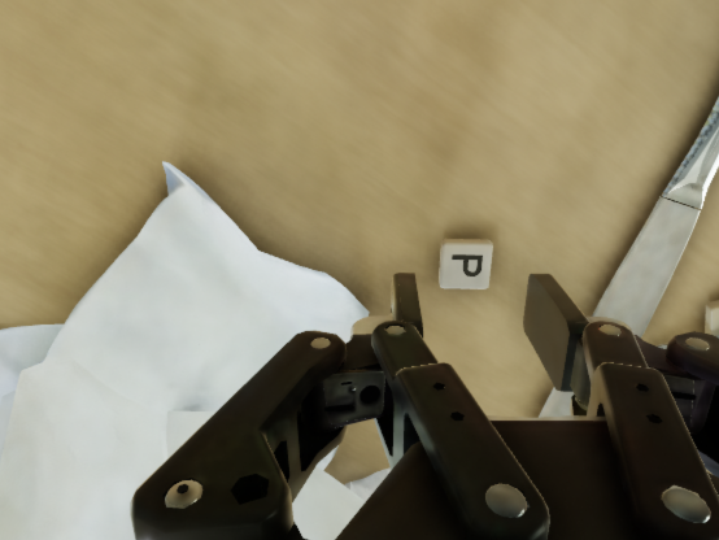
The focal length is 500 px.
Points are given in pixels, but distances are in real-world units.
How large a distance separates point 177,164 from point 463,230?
0.348 feet

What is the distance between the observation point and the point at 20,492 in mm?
144

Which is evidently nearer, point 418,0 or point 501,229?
point 418,0

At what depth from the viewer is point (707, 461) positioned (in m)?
0.11

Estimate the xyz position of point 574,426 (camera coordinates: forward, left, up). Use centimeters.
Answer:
(9.5, -4.1, -3.0)

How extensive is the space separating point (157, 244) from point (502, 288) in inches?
5.10

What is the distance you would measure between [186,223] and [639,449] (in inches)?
5.88

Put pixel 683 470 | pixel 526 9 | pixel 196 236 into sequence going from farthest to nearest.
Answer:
1. pixel 196 236
2. pixel 526 9
3. pixel 683 470

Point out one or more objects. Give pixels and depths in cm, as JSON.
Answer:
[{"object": "tile", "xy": [462, 257], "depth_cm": 18.1}]

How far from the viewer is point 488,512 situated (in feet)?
0.22

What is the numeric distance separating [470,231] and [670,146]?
0.07 meters

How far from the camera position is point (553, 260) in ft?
0.61

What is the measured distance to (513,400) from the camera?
0.21 m

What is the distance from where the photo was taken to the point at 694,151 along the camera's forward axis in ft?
0.53

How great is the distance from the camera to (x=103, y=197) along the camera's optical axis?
18.4 centimetres

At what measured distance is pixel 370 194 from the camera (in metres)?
0.18

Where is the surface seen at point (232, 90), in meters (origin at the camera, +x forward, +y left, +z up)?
(0.167, 0.042, 0.061)

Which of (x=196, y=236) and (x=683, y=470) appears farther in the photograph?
(x=196, y=236)
